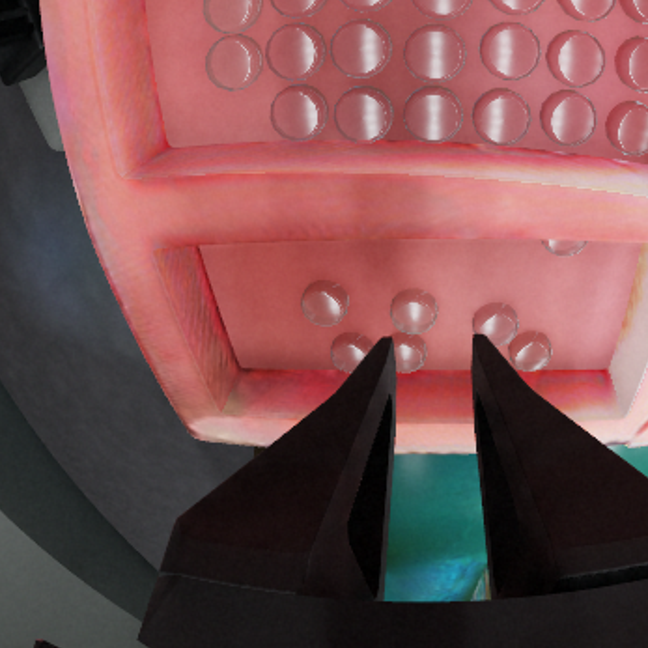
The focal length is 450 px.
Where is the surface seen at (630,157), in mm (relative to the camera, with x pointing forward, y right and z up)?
(92, 78, 43)

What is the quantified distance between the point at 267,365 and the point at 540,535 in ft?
0.41

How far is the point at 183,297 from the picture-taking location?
128 mm

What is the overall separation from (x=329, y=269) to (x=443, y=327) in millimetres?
40

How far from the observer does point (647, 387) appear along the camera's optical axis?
0.358ft

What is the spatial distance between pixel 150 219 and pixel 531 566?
0.350 ft

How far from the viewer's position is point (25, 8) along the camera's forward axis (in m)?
0.49

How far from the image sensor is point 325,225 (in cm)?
9.7

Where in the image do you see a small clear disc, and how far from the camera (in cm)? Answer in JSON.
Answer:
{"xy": [324, 312], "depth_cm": 13.5}

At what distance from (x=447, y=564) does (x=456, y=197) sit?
273mm

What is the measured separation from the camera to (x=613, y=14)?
71 millimetres

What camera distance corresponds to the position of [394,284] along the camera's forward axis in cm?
13.1

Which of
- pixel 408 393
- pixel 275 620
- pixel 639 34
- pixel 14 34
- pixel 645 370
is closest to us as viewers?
pixel 275 620

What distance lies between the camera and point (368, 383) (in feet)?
0.29

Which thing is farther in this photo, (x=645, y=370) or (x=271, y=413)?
(x=271, y=413)

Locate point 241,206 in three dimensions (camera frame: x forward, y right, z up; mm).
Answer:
(99, -19, 26)

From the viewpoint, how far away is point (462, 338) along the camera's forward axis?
0.14 meters

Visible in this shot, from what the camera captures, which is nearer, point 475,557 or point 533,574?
point 533,574
